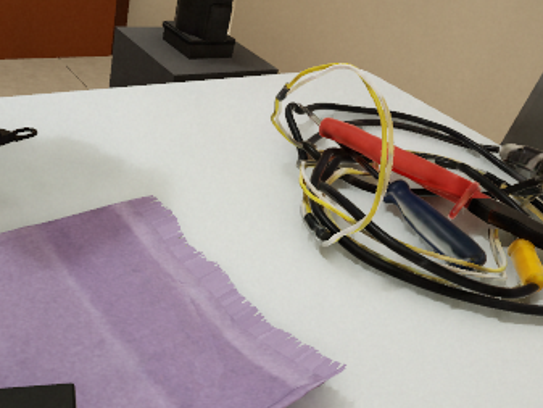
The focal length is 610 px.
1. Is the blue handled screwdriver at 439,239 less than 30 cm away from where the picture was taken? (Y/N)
N
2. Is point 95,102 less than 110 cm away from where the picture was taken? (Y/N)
Y
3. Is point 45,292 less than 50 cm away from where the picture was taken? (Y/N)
Y
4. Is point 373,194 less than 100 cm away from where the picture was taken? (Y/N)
Y
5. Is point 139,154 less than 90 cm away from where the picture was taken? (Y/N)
Y
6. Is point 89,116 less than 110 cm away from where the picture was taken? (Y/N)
Y
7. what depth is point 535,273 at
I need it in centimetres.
41.2 cm from the camera.
